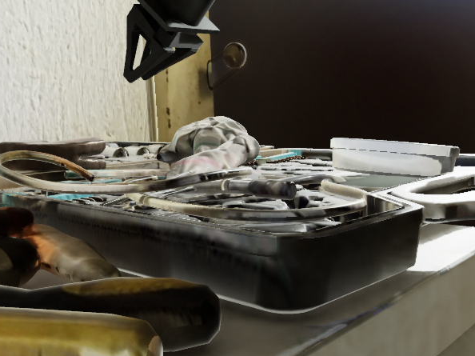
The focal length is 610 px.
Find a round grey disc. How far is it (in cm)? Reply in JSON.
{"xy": [353, 160], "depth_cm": 49.2}
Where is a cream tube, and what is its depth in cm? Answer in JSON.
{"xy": [203, 209], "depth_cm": 34.3}
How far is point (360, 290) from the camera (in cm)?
30.7
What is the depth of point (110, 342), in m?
0.187
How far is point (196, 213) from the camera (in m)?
0.345
